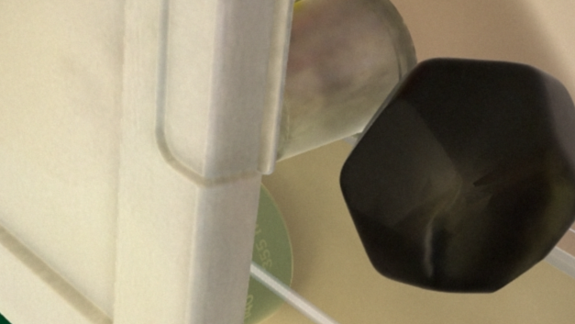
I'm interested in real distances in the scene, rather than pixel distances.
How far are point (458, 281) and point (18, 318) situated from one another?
0.102m

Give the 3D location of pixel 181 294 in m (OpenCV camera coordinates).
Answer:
(-0.019, 0.023, 0.190)

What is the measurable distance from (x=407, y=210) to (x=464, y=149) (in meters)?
0.020

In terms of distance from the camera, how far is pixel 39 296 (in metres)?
0.233

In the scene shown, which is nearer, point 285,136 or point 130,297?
point 130,297

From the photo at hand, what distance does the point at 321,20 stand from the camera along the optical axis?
0.300 m

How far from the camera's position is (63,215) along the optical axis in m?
0.221

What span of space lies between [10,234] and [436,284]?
99 mm

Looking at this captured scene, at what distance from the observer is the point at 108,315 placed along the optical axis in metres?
0.218

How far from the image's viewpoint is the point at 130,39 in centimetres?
18.0

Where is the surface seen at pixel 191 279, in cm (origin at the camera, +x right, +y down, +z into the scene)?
(-1.7, 2.0, 18.7)

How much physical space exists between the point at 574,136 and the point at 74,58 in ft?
0.405

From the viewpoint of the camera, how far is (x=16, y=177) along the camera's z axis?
0.232 m

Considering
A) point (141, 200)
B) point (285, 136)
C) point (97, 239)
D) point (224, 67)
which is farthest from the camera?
point (285, 136)

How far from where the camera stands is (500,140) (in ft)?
0.799

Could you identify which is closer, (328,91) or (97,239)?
(97,239)

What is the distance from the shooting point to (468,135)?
0.246 m

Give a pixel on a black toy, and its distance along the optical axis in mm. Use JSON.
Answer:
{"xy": [421, 184], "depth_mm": 249}
